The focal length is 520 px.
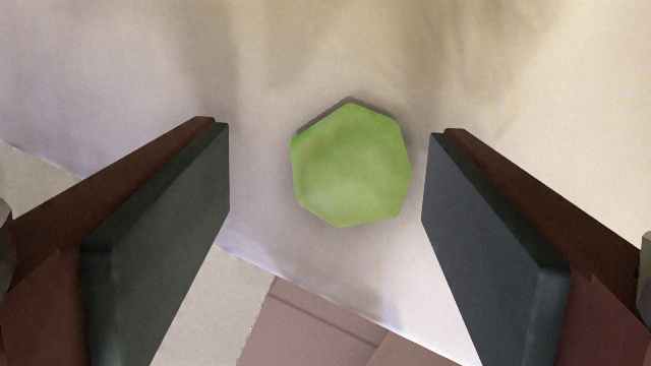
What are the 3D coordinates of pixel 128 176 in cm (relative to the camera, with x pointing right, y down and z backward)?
(-2.5, -0.1, -6.7)

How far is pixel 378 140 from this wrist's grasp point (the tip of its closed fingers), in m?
0.020

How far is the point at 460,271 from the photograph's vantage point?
0.254ft

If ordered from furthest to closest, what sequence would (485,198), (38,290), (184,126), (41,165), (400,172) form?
(41,165)
(400,172)
(184,126)
(485,198)
(38,290)

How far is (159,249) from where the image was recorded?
64mm

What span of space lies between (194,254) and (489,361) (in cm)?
4.6

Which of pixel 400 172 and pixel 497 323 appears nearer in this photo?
pixel 497 323

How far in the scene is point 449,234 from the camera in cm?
8.5

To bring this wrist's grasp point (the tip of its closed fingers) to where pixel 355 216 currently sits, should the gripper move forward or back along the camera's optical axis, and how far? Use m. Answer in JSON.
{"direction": "forward", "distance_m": 0.022}

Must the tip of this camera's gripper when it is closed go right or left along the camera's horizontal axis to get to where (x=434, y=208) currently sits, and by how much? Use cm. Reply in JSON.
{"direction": "right", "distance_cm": 2.0}

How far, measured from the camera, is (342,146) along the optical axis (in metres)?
0.124

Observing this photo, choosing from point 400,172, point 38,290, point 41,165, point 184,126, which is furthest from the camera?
point 41,165

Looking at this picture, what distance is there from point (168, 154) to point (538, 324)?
0.055 m

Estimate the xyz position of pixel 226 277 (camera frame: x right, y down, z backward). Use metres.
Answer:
(-0.129, 0.123, -0.680)

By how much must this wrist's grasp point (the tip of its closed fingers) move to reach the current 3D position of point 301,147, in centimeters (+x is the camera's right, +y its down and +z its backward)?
(-0.6, -0.6, -1.7)

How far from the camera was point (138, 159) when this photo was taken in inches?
2.92

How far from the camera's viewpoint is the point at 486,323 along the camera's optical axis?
0.211 feet

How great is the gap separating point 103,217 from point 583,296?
1.88 inches

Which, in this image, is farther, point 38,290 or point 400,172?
point 400,172

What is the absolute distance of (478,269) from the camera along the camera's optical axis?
0.069 metres

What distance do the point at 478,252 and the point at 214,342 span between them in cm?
69.7

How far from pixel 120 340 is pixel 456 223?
5.1cm

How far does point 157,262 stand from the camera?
0.208 feet

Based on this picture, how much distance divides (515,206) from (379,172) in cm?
6.2

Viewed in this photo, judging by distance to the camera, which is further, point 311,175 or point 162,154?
point 311,175

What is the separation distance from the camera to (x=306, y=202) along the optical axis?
130mm

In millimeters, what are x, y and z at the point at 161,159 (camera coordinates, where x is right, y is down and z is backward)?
(-24, -3, -75)
